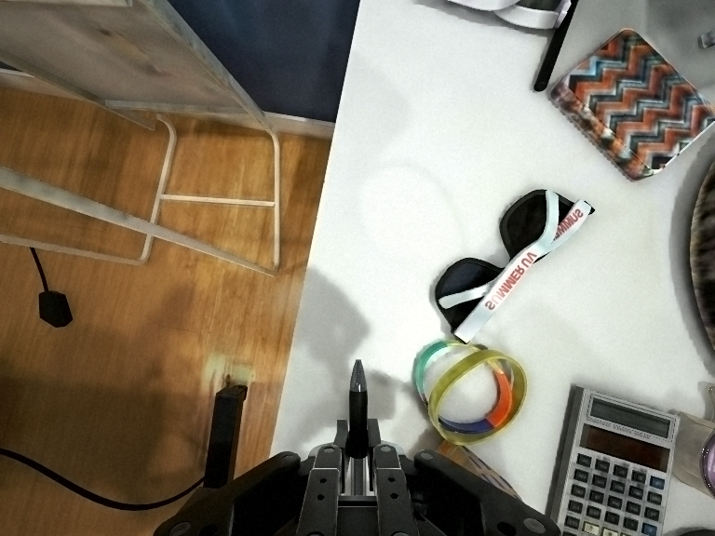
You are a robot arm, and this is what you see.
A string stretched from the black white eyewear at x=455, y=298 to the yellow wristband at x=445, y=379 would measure 2.2 in.
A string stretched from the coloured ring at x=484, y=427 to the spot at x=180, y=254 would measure 41.9 in.
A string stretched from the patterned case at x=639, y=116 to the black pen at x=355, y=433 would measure 12.4 in.
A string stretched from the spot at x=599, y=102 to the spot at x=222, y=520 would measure 13.5 in.
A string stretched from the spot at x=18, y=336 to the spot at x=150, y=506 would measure 34.2 in.
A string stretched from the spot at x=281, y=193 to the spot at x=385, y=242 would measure 33.9 in.
